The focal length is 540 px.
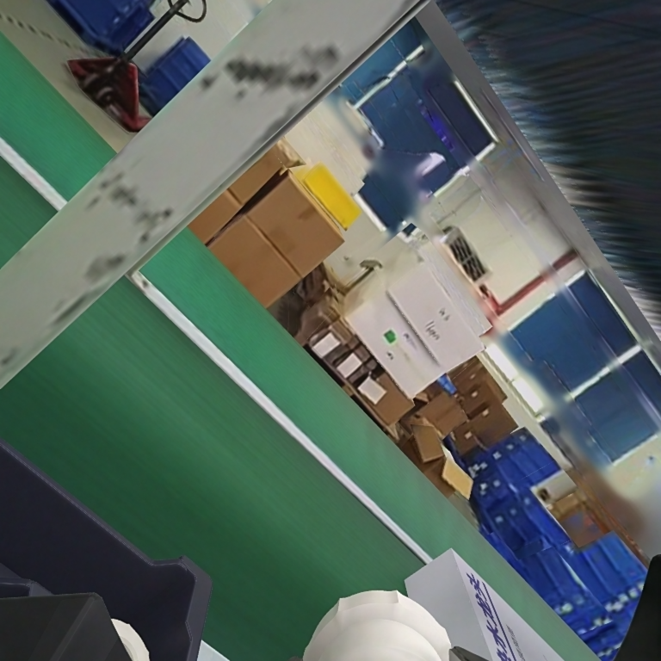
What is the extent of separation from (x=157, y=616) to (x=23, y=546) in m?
0.088

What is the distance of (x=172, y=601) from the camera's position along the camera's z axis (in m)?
0.327

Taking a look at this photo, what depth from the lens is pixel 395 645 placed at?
0.131 m

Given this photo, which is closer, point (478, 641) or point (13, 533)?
point (13, 533)

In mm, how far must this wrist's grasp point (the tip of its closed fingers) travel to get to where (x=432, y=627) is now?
22

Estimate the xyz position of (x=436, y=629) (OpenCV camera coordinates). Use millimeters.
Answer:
(30, 84, 153)

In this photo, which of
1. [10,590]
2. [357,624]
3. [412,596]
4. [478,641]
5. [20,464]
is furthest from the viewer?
[412,596]

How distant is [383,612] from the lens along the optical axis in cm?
15.2

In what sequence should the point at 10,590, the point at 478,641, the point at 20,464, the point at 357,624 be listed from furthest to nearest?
the point at 478,641 → the point at 20,464 → the point at 10,590 → the point at 357,624

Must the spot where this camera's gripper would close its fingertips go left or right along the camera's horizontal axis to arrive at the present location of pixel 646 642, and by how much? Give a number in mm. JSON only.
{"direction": "right", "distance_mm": 16}

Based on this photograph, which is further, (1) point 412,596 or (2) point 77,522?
(1) point 412,596

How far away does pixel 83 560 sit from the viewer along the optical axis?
321 mm

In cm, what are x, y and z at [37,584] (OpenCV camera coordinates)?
(-15.2, 13.2, 28.1)

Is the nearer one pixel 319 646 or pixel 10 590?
pixel 319 646

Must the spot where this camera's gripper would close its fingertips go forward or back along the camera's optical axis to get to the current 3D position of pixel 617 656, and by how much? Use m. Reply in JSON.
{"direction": "back", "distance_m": 0.088}

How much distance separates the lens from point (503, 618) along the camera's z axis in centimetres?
77.3

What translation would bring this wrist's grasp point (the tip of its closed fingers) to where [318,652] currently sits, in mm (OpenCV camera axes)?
(-14, 3, 11)

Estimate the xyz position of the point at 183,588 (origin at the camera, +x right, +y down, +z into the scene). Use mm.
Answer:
(-89, 156, 329)

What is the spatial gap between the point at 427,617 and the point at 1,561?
280 millimetres

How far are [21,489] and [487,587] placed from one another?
71.6 cm

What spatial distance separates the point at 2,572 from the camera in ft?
1.036

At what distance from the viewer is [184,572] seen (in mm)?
327

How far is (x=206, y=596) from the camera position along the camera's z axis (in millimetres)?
325

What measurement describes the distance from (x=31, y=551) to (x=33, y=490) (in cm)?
4.3

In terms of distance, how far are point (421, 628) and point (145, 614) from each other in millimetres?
250

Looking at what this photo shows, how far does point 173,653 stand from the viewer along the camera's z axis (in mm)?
294

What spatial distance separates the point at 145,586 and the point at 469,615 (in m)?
0.507
